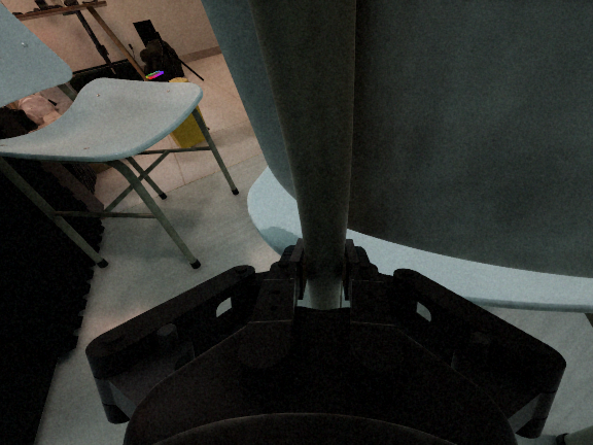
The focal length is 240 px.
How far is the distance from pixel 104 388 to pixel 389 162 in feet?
0.35

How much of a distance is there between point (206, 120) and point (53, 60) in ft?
3.67

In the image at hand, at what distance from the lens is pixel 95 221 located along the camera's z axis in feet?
3.42

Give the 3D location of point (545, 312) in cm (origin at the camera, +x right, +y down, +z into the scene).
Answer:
(56.3, 20.2, 48.6)

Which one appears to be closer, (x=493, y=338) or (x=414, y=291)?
(x=493, y=338)

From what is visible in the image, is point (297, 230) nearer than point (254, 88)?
No

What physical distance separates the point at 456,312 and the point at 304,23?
0.297 feet

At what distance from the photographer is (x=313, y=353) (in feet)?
0.22

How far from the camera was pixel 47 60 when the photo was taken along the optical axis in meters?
0.78

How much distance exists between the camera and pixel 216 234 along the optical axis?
36.21 inches

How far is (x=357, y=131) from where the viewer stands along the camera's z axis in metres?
0.08

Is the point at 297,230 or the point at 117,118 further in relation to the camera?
the point at 117,118

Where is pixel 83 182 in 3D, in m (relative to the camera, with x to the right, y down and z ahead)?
(-0.960, -0.184, 1.246)

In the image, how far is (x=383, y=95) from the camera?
64 mm

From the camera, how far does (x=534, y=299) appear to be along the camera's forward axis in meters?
0.15

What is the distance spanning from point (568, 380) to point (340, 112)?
69.2 centimetres

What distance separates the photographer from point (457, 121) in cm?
5.9
